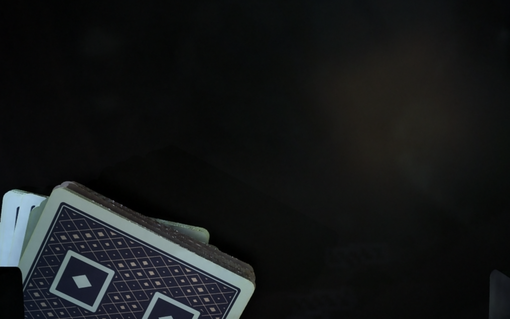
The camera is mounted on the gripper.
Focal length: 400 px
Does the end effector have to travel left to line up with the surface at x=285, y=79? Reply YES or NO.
NO

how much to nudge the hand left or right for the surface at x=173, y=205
36 millimeters left

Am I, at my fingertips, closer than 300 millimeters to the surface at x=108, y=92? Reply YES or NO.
YES

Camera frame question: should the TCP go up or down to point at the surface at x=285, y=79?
up

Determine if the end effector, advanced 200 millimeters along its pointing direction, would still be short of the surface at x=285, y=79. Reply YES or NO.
NO

